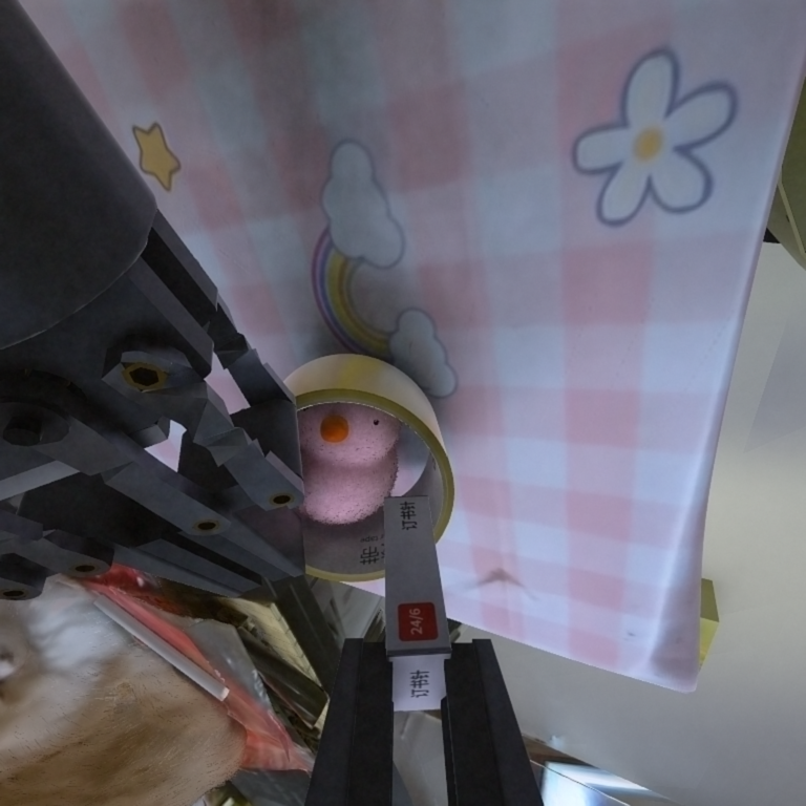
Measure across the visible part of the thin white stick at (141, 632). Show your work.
Real span ≈ 16.0 cm
Edge pixels: (96, 598), (225, 695)
Span in pixels = √((225 - 96)² + (695 - 598)²) = 161 px
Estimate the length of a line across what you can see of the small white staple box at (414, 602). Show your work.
Real span ≈ 1.5 cm
Edge pixels: (385, 604), (443, 602)
Span in pixels = √((443 - 385)² + (604 - 602)²) = 58 px
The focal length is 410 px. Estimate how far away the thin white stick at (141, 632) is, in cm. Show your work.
Distance from the camera = focal length · real span / span in pixels = 410 · 16.0 / 161 = 40.7 cm
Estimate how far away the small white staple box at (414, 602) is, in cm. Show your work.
Distance from the camera = focal length · real span / span in pixels = 410 · 1.5 / 58 = 10.6 cm
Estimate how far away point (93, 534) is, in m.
0.102
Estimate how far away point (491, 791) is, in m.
0.075
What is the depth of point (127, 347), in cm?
6.0
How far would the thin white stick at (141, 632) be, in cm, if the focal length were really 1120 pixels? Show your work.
Distance from the camera = focal length · real span / span in pixels = 1120 · 16.0 / 161 = 111.3 cm
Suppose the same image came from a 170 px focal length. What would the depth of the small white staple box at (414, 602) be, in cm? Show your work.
Distance from the camera = focal length · real span / span in pixels = 170 · 1.5 / 58 = 4.4 cm
